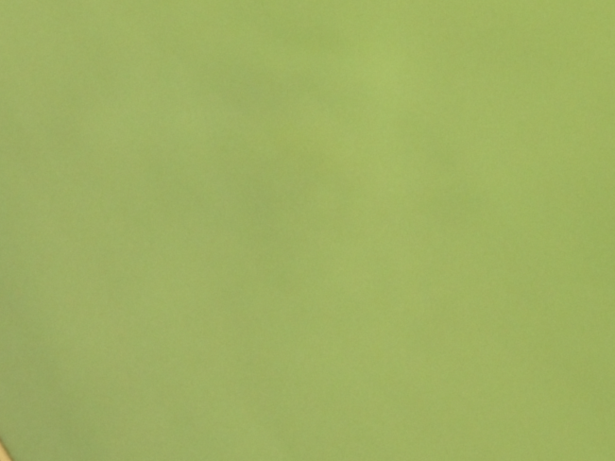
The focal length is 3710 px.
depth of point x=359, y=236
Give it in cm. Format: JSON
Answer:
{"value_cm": 59.0}
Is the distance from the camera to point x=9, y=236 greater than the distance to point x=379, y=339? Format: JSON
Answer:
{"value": true}
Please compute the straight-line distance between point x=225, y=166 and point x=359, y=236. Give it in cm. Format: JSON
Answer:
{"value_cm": 5.9}
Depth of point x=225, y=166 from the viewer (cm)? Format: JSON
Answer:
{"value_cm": 64.3}
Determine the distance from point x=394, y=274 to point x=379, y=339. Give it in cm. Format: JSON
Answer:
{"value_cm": 2.9}
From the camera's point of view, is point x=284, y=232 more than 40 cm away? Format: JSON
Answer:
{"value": true}
